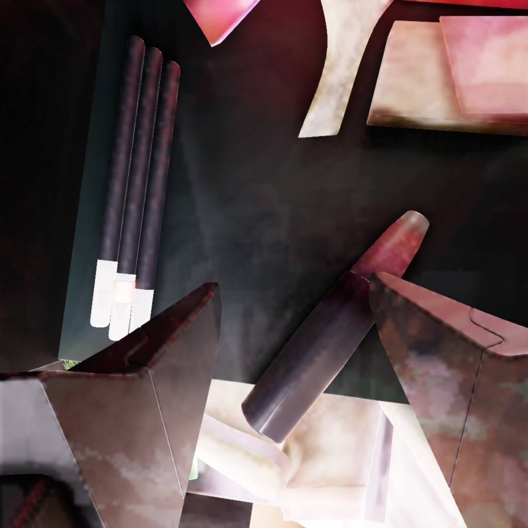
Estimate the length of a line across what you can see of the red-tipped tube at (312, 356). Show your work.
True span ≈ 2.3 cm
Edges: (289, 339), (336, 374)
Apparent span = sqrt((336 - 289)^2 + (374 - 339)^2) = 59 px
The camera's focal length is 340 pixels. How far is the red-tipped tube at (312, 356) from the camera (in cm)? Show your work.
Depth = focal length * true span / apparent span = 340 * 2.3 / 59 = 13.3 cm
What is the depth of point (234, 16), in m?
0.135
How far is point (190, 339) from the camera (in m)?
0.079
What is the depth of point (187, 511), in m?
0.560
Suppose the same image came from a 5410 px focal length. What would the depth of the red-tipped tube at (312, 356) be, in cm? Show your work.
Depth = focal length * true span / apparent span = 5410 * 2.3 / 59 = 210.9 cm
